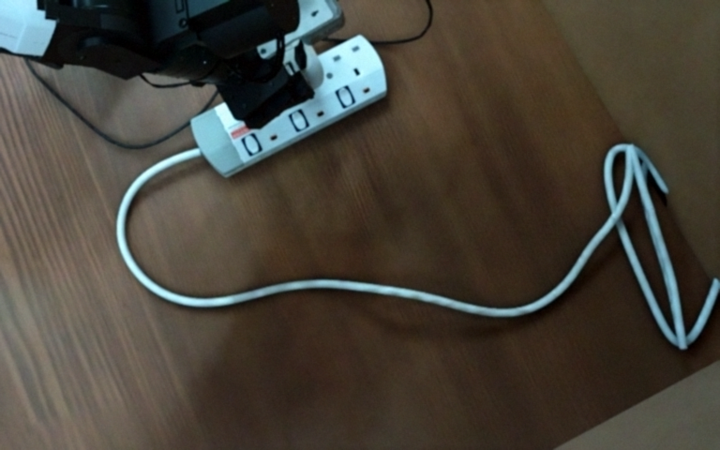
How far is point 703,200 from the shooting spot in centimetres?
70.6

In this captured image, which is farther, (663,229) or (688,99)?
(663,229)

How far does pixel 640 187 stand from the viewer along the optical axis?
0.74 meters

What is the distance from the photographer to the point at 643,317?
2.475 feet

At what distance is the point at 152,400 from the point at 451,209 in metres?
0.36

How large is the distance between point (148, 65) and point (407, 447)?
17.10 inches

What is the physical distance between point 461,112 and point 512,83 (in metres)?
0.07

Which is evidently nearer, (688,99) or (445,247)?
(688,99)

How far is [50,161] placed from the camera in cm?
78.2

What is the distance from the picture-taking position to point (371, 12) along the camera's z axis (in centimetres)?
81.8

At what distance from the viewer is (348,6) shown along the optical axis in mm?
820

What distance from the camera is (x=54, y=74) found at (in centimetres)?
80.1

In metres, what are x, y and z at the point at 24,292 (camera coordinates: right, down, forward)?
(-0.340, 0.068, 0.754)

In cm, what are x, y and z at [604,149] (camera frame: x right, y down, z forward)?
(25.9, -8.0, 78.9)

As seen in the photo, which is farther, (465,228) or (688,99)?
(465,228)

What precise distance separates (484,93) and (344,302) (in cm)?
27.0

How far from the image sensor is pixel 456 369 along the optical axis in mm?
742

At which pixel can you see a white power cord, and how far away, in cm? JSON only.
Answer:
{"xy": [655, 309], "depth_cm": 74.1}
